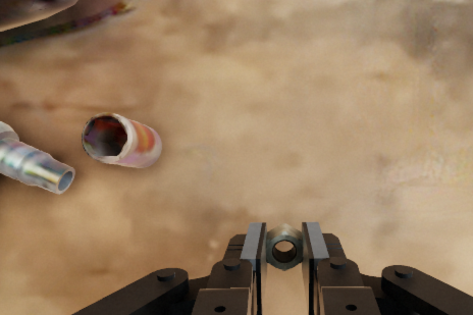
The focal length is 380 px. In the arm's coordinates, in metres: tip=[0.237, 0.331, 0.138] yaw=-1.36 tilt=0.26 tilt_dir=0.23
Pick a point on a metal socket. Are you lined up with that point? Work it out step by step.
Metal socket: at (142, 145)
Where the gripper would land: (284, 237)
Gap right in the picture ~ -0.062 m
Gap up in the picture ~ 0.045 m
Picture right, in the arm's axes = (cos(yaw), sin(yaw)) = (cos(-1.36), sin(-1.36)) = (0.209, -0.978)
Picture up, in the arm's axes = (-sin(yaw), cos(yaw)) = (0.978, 0.209)
Move = gap right * picture right + gap up * picture up = -0.062 * (0.209, -0.978) + 0.045 * (0.978, 0.209) = (0.031, 0.070) m
Goal = tip + move = (0.237, 0.331) + (0.031, 0.070) = (0.268, 0.401) m
Length of the move = sqrt(0.031**2 + 0.070**2) = 0.077 m
Lined up (within 0.02 m)? 0.077 >= 0.02, so no
